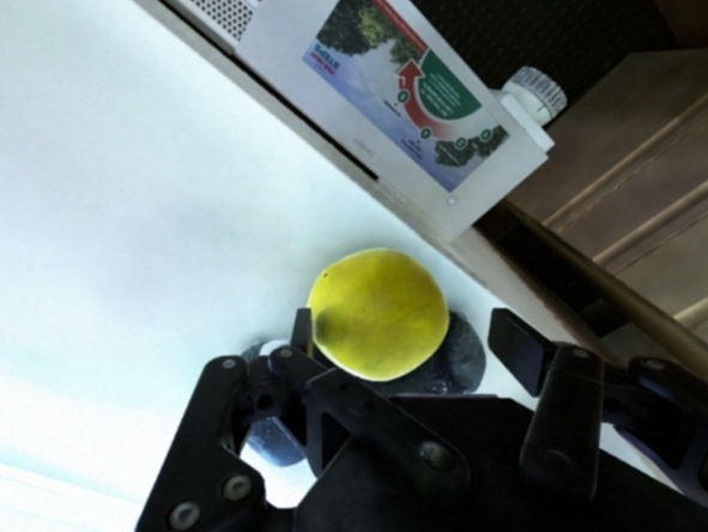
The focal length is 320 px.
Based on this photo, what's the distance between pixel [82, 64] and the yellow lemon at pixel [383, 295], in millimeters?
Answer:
173 mm.
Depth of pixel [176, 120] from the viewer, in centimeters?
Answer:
14.4 cm.
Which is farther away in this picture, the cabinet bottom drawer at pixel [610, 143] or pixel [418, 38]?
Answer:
The cabinet bottom drawer at pixel [610, 143].
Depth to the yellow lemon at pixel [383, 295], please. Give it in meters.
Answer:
0.146 m.
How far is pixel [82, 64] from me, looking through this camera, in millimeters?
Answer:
126 mm.
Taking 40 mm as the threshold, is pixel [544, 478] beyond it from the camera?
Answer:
Yep.
